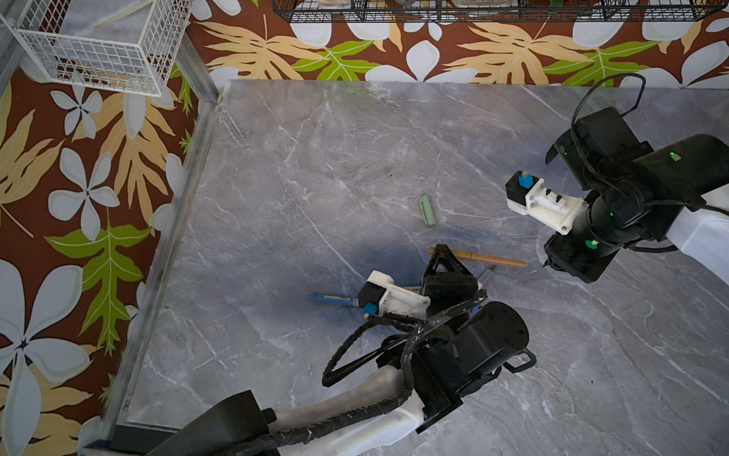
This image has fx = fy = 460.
Of the black wire basket near 523,9 and the blue pen near 343,300, which sits deeper in the scene? Reply in plain English.

Farther: the blue pen

Which of pixel 213,174 or the brown pen near 508,262 is the shorter distance from the camera? Reply in plain English.

The brown pen near 508,262, I think.

How far does the camera sit from pixel 144,170? Answer in millimetres. Reply in plain English.

About 843 millimetres.

Could you estimate how much farther pixel 394,166 is from the camera than the white wire basket near 11,22? Answer in millimetres. Reply in plain English.

356 millimetres.

How far does pixel 306,109 lie from the point of view of this shot? Answer in millimetres. Reply in plain English.

The depth is 943 millimetres.

How far back from the lens is pixel 197,128? Answer in millimetres. Reply in plain English.

Close to 1011 millimetres.

am i right that pixel 64,116 is further from camera than pixel 647,87

no

